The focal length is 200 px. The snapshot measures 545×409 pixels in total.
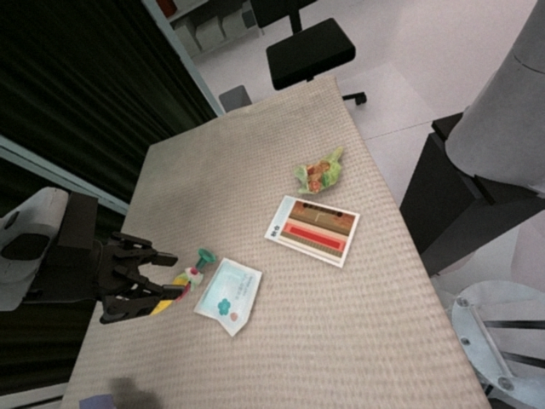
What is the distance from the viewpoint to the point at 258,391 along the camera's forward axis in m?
0.266

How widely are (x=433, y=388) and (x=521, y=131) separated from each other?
0.301 metres

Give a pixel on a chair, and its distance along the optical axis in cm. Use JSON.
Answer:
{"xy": [329, 41], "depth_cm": 108.5}

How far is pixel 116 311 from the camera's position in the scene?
0.233 metres

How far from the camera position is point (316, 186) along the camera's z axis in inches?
14.07

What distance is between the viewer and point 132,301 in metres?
0.253

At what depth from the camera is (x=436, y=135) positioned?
35.7cm

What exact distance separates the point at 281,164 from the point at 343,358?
0.343 metres

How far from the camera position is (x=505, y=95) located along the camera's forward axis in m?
0.228

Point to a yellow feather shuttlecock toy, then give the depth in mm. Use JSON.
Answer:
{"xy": [192, 275], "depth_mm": 353}

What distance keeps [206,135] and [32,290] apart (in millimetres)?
484

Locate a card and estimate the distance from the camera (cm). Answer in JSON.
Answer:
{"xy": [322, 234], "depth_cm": 33.3}

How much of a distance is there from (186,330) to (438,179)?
20.13 inches

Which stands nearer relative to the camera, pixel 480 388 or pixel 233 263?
pixel 480 388

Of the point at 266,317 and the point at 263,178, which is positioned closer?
the point at 266,317

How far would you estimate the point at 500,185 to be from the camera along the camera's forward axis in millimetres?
278

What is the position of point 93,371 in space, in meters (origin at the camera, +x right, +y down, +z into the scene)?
(-0.315, 0.293, 0.358)

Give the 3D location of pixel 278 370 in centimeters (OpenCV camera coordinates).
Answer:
(0.8, 22.0, 27.0)

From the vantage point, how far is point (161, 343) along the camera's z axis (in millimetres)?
340

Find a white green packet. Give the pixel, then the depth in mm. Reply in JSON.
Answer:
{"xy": [231, 291], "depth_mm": 328}
